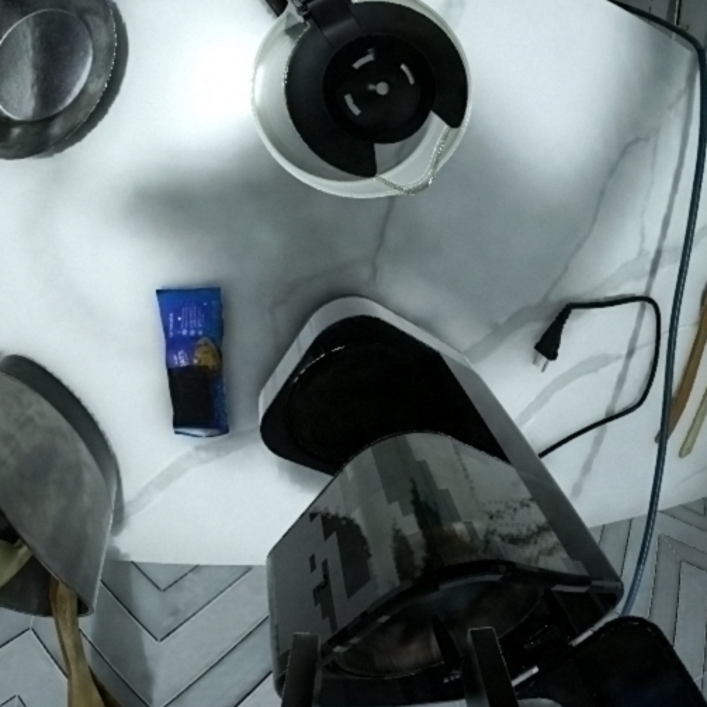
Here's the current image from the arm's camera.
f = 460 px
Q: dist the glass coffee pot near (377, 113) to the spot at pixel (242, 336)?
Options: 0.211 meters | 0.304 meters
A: 0.211 meters
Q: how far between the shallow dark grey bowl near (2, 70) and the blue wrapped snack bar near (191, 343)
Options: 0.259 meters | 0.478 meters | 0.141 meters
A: 0.259 meters
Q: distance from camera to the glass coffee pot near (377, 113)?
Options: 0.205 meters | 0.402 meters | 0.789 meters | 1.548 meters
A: 0.205 meters
